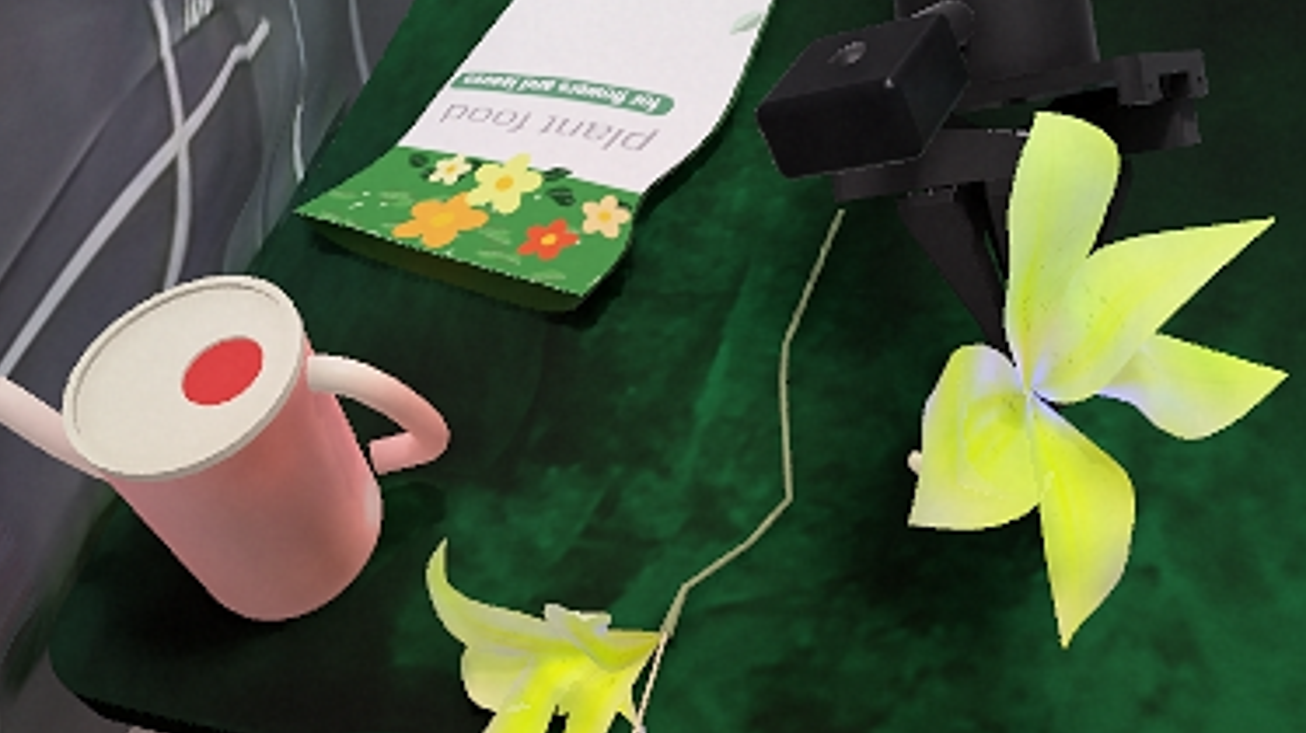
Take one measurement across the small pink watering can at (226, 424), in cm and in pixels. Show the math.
Real span ~ 14.5 cm
Endpoints: (106, 328), (376, 544)
Apparent span = sqrt((376 - 106)**2 + (544 - 328)**2) = 346 px
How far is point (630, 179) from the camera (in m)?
0.716
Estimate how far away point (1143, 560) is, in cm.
54.5
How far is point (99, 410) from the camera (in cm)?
55.6
